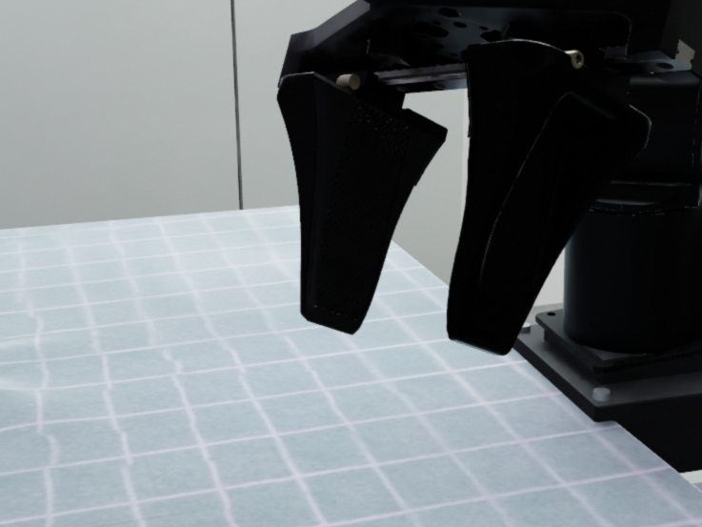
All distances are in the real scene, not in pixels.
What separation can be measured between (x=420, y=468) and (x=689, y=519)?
0.128 meters

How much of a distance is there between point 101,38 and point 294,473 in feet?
5.098

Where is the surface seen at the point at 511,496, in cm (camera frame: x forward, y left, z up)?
(53.2, -7.5, -10.9)

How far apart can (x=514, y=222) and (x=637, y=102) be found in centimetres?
32.9

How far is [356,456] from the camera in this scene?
0.571 metres

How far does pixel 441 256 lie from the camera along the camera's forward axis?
2.296m

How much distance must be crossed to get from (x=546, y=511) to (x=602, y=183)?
257mm

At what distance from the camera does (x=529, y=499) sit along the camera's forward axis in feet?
1.736

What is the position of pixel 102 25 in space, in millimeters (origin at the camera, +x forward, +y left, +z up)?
(1966, 430, 411)

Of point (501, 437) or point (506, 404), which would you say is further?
point (506, 404)

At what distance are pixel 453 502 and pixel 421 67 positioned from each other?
251mm

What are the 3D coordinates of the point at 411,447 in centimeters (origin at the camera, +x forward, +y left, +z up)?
(58.0, -3.1, -9.4)

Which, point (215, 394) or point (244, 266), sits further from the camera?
point (244, 266)

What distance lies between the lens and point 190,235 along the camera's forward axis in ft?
3.114

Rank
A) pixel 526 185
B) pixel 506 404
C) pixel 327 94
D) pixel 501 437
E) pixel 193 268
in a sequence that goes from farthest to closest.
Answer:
1. pixel 193 268
2. pixel 506 404
3. pixel 501 437
4. pixel 327 94
5. pixel 526 185

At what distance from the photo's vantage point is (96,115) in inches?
79.02

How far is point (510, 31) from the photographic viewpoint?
0.984ft

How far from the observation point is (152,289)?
0.820m

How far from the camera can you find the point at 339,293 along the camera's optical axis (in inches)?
13.29

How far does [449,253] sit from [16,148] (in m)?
0.864

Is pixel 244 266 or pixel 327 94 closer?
pixel 327 94

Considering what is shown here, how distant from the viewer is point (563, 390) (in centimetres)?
64.1

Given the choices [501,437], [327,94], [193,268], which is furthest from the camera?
[193,268]
